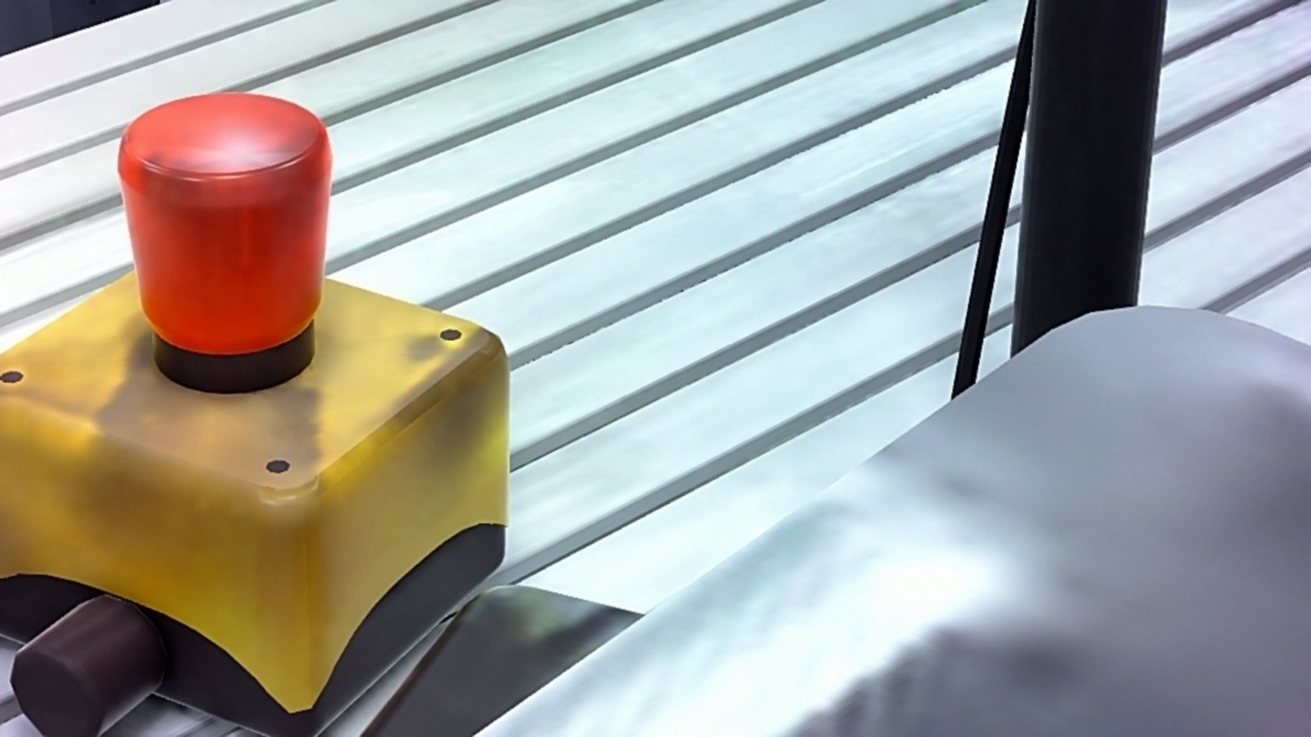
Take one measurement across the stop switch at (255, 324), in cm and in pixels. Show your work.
Real size ≈ 11.0 cm
Edges: (255, 95), (255, 731)
Size in pixels = 731 - 95 = 636 px
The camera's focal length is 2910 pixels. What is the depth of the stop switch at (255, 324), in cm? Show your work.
Depth = focal length * real size / size in pixels = 2910 * 11.0 / 636 = 50.3 cm
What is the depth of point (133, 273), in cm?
54.2
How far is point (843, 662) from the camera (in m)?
0.42
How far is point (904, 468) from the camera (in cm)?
46.3
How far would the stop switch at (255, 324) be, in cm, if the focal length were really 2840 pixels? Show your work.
Depth = focal length * real size / size in pixels = 2840 * 11.0 / 636 = 49.1 cm
